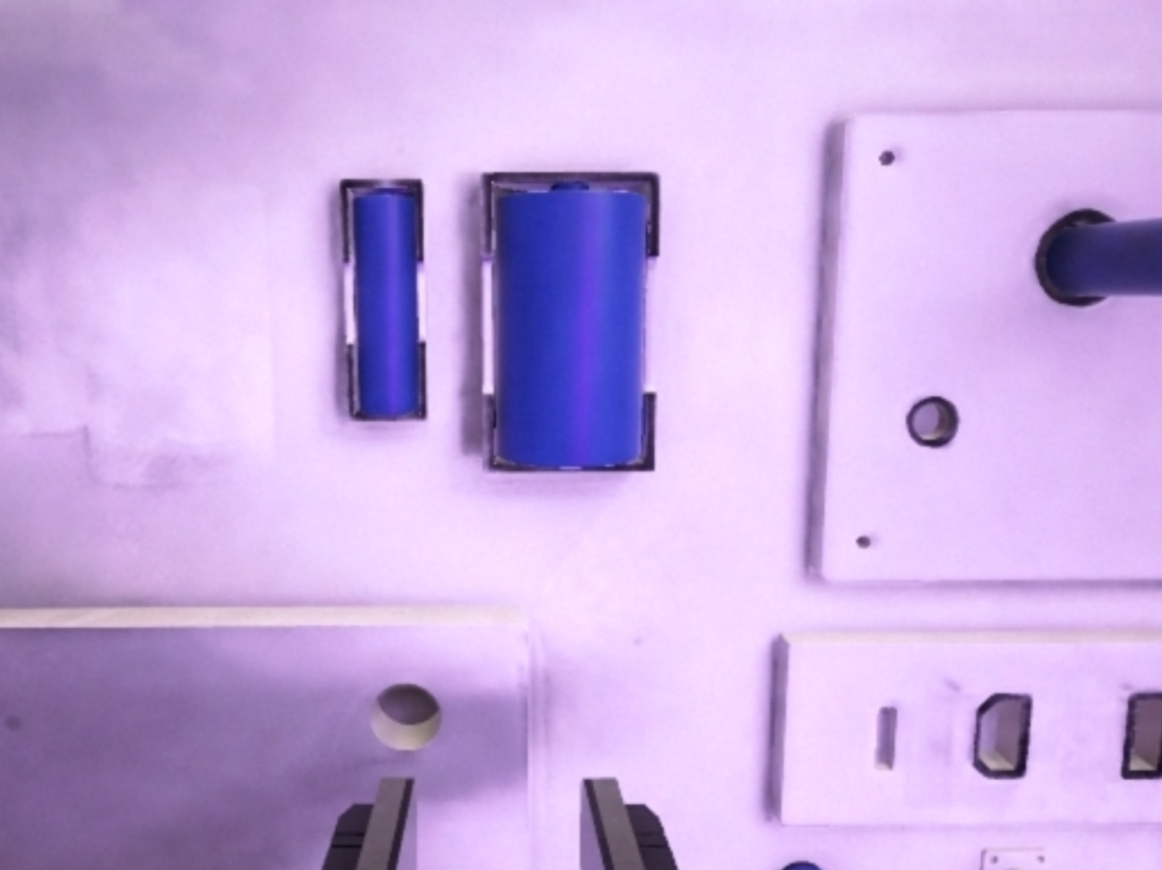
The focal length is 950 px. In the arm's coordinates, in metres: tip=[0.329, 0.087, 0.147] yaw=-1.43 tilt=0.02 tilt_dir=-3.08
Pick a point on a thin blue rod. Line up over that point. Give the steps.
Thin blue rod: at (381, 266)
Going straight down, the gripper lands at: (497, 723)
Error right in the image ≈ -0.026 m
Error up in the image ≈ 0.111 m
Image right, in the arm's axes = (cos(yaw), sin(yaw)) = (cos(-1.43), sin(-1.43)) = (0.140, -0.990)
Image up, in the arm's axes = (-sin(yaw), cos(yaw)) = (0.990, 0.140)
Move = error right × image right + error up × image up = -0.026 × (0.140, -0.990) + 0.111 × (0.990, 0.140) = (0.106, 0.041) m
Goal = tip + move = (0.329, 0.087) + (0.106, 0.041) = (0.435, 0.128) m
Distance to move = √(0.106² + 0.041²) = 0.114 m
Lined up before moving (within 0.02 m)? 0.114 ≥ 0.02, so no
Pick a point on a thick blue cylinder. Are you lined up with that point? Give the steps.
Thick blue cylinder: at (576, 331)
Going straight down, the gripper lands at: (497, 723)
Error right in the image ≈ 0.017 m
Error up in the image ≈ 0.097 m
Image right, in the arm's axes = (cos(yaw), sin(yaw)) = (cos(-1.43), sin(-1.43)) = (0.140, -0.990)
Image up, in the arm's axes = (-sin(yaw), cos(yaw)) = (0.990, 0.140)
Move = error right × image right + error up × image up = 0.017 × (0.140, -0.990) + 0.097 × (0.990, 0.140) = (0.098, -0.003) m
Goal = tip + move = (0.329, 0.087) + (0.098, -0.003) = (0.427, 0.084) m
Distance to move = √(0.098² + (-0.003)²) = 0.098 m
Lined up (within 0.02 m)? 0.098 ≥ 0.02, so no
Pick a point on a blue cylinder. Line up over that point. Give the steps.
Blue cylinder: at (1129, 259)
Going straight down, the gripper lands at: (497, 723)
Error right in the image ≈ 0.127 m
Error up in the image ≈ 0.111 m
Image right, in the arm's axes = (cos(yaw), sin(yaw)) = (cos(-1.43), sin(-1.43)) = (0.140, -0.990)
Image up, in the arm's axes = (-sin(yaw), cos(yaw)) = (0.990, 0.140)
Move = error right × image right + error up × image up = 0.127 × (0.140, -0.990) + 0.111 × (0.990, 0.140) = (0.128, -0.110) m
Goal = tip + move = (0.329, 0.087) + (0.128, -0.110) = (0.457, -0.023) m
Distance to move = √(0.128² + (-0.110)²) = 0.169 m
Lined up before moving (within 0.02 m)? 0.169 ≥ 0.02, so no
